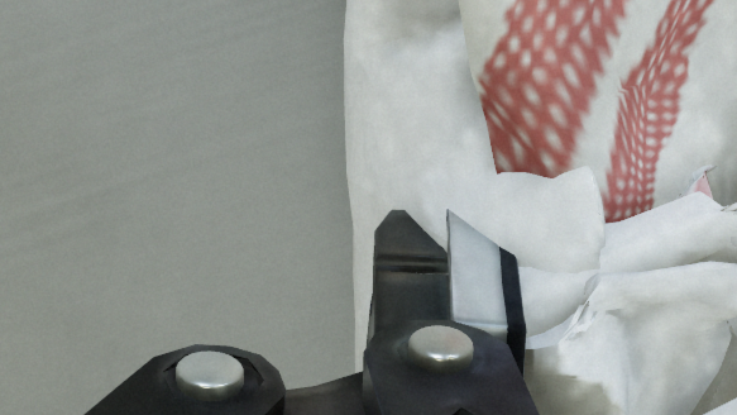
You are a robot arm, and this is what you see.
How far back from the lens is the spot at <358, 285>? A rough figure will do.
18 cm.
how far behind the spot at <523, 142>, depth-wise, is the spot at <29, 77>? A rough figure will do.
11 cm.
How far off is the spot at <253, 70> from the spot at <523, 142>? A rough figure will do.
11 cm.
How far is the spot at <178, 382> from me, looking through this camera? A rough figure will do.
12 cm.
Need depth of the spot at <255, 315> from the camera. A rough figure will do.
27 cm.
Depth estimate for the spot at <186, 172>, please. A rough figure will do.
26 cm.
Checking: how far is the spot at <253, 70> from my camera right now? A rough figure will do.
25 cm.
